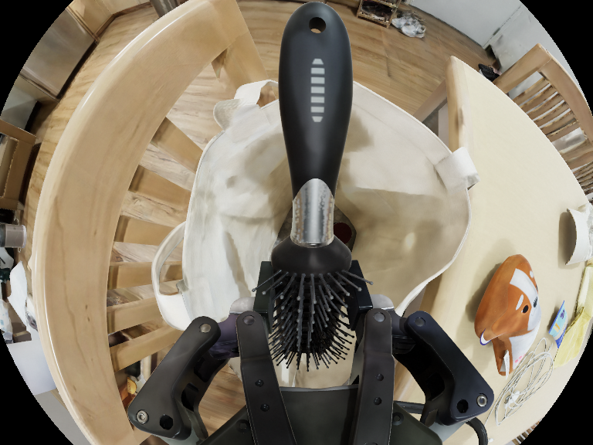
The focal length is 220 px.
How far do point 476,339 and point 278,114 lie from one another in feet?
1.094

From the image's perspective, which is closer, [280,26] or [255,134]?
[255,134]

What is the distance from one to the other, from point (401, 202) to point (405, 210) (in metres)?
0.013

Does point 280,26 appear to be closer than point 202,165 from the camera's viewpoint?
No

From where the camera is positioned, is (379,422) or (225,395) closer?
(379,422)

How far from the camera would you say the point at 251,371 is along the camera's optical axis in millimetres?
60

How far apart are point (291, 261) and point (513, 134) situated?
1.271 ft

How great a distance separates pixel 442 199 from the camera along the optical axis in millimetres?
193

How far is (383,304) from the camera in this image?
95 millimetres

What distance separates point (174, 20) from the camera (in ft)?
0.278

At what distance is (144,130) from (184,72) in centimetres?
5.4

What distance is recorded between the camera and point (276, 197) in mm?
379

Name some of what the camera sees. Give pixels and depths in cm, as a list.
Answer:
- dark shoe (379,11): 97.5 cm
- wooden chair (499,84): 29.1 cm
- black hair brush (312,249): 10.4 cm

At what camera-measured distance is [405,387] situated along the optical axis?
0.167 metres

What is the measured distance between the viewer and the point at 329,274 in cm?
10.9

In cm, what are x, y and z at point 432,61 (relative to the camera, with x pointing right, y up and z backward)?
(100.6, 118.9, -106.4)

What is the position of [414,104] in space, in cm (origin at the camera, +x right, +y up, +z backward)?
(69.3, 69.3, -101.7)

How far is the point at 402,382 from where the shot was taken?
0.171 m
